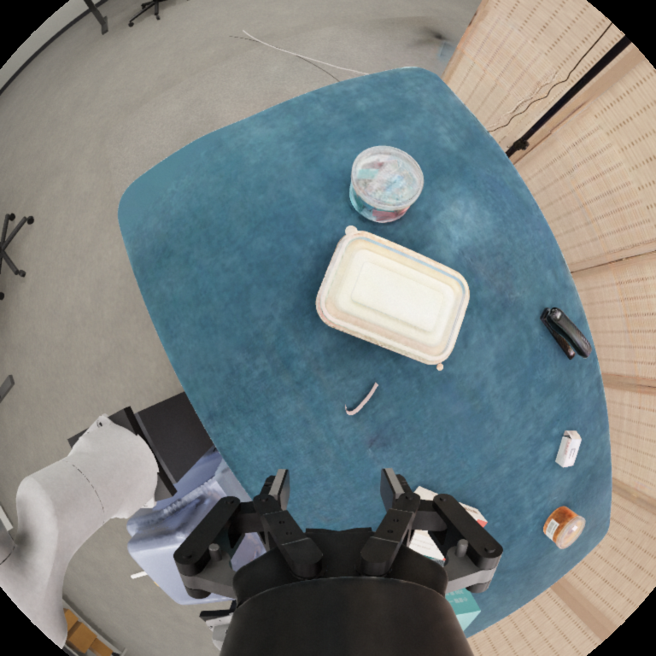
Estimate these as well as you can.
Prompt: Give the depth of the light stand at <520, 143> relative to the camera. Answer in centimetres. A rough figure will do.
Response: 58 cm.

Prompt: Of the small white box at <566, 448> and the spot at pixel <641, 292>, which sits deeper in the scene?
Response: The spot at pixel <641, 292>.

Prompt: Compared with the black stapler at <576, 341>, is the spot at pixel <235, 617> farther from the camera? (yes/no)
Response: No.

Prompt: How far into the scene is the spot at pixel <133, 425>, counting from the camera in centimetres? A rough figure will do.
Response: 38 cm.

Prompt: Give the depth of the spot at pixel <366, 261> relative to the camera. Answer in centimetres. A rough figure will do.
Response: 34 cm.

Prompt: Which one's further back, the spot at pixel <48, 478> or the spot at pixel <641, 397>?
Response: The spot at pixel <641, 397>.

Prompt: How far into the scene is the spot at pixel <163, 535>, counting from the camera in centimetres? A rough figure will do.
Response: 38 cm.

